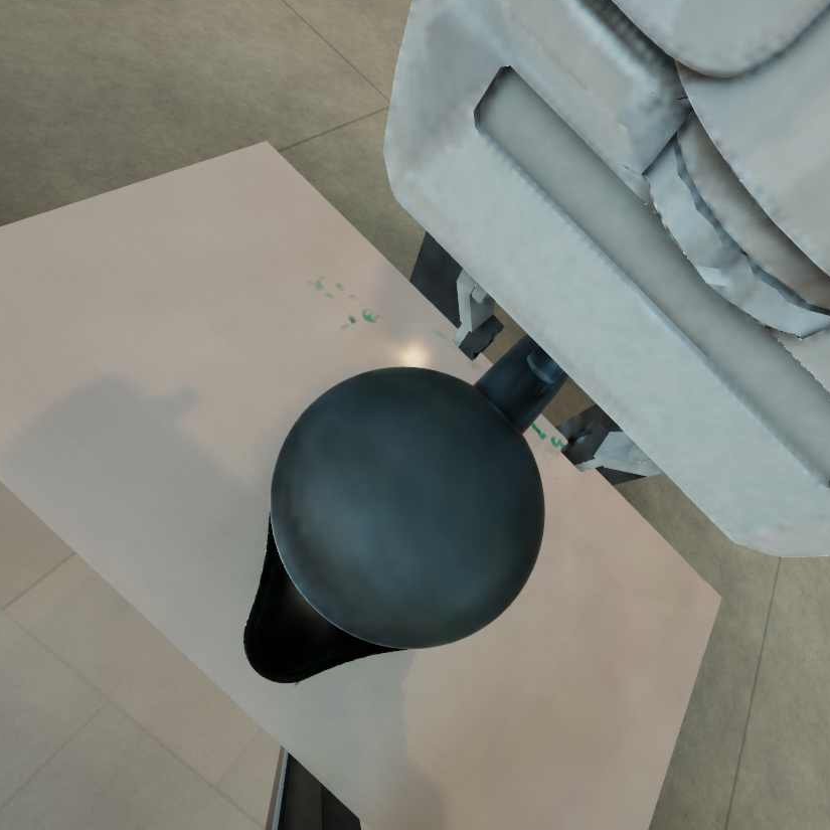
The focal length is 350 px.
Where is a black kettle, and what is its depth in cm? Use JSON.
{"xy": [457, 480], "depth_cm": 12.7}
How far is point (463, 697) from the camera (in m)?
0.312
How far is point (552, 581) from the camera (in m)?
0.374
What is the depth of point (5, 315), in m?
0.289
